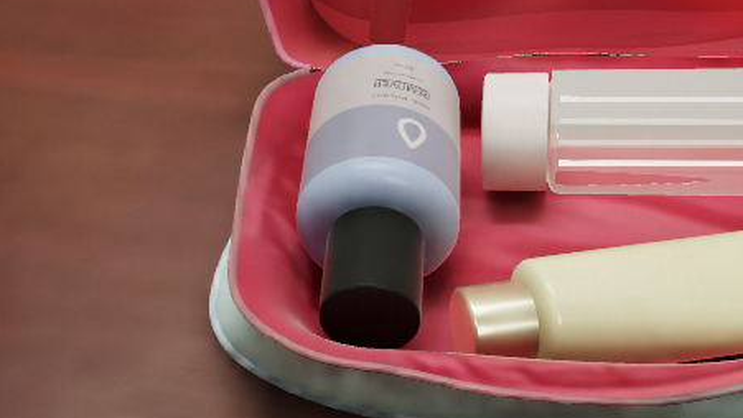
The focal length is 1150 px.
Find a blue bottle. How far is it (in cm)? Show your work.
Position in the image: (401, 97)
Edge pixels: (304, 151), (459, 164)
Apparent size = sqrt((459 - 304)^2 + (164 - 151)^2) = 156 px
True size ≈ 4.4 cm
Depth = focal length * true size / apparent size = 1150 * 4.4 / 156 = 32.4 cm
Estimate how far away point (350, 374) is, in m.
0.29
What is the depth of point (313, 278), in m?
0.33
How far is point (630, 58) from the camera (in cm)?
36.3
